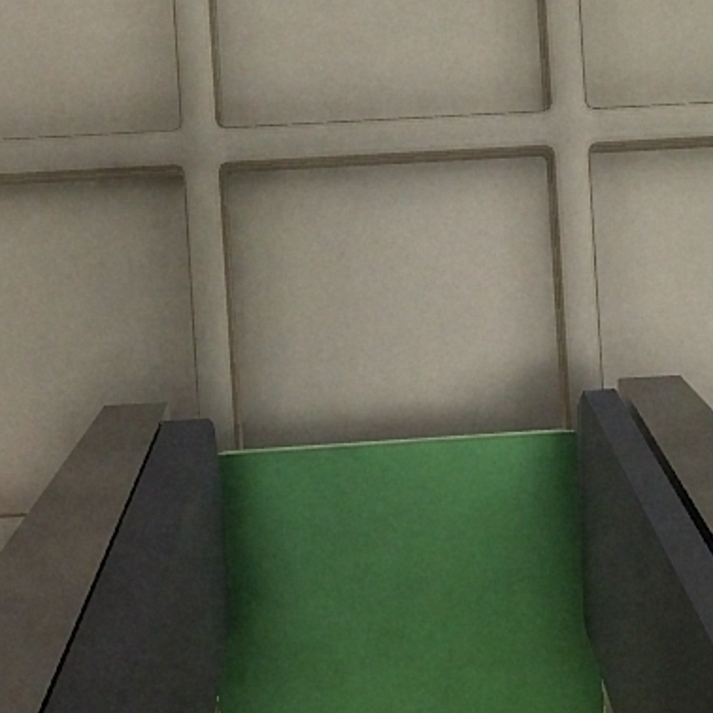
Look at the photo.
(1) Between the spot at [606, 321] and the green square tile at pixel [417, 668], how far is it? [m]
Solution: approximately 0.034 m
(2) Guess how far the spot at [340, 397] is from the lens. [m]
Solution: approximately 0.089 m
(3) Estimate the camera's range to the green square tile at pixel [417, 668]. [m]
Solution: approximately 0.071 m
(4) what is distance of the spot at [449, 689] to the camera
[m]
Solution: approximately 0.071 m
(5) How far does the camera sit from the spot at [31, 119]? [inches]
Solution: approximately 3.6 in
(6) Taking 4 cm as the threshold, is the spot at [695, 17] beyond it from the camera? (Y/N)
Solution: Y
